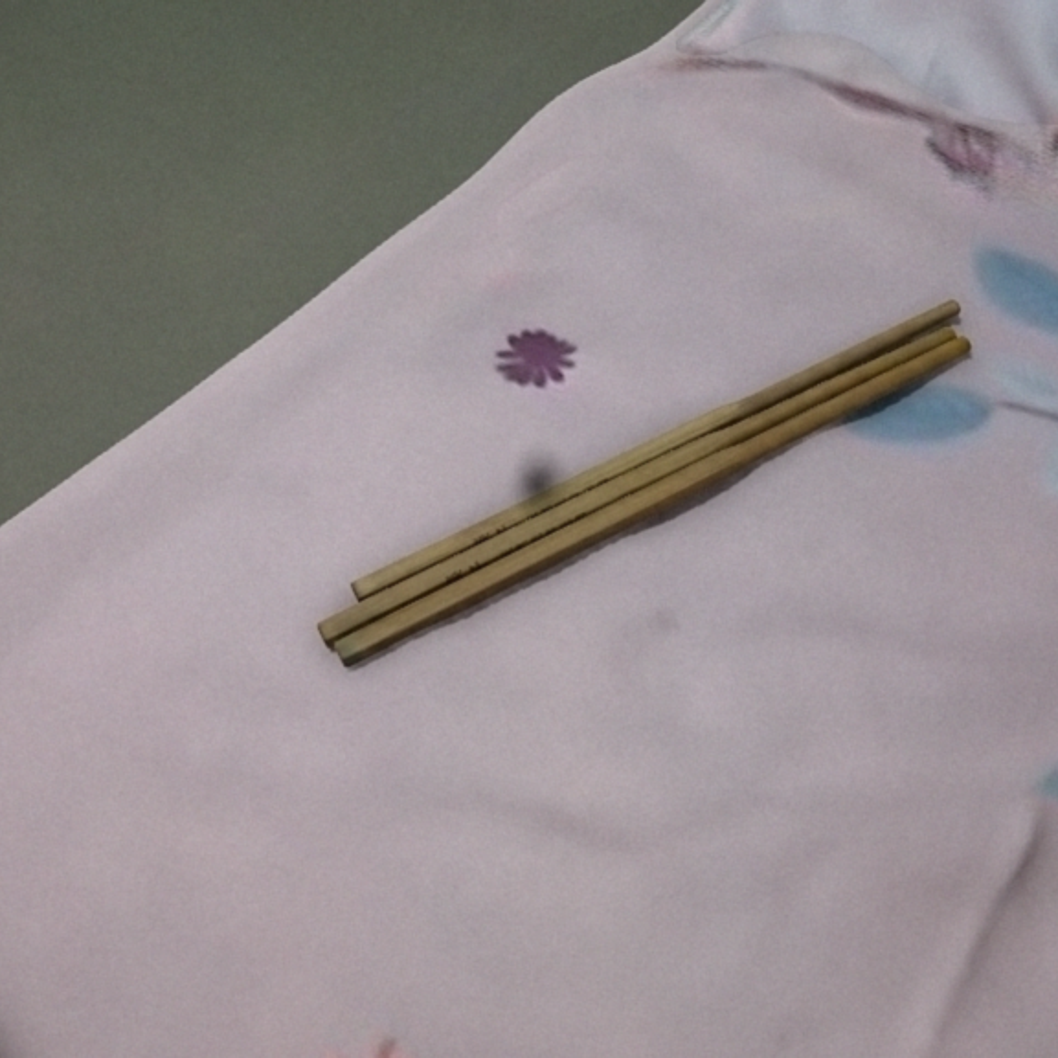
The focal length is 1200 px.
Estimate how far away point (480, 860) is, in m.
0.308
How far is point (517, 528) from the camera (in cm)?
35.4
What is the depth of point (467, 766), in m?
0.320
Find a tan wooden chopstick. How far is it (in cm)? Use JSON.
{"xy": [382, 603], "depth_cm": 34.7}
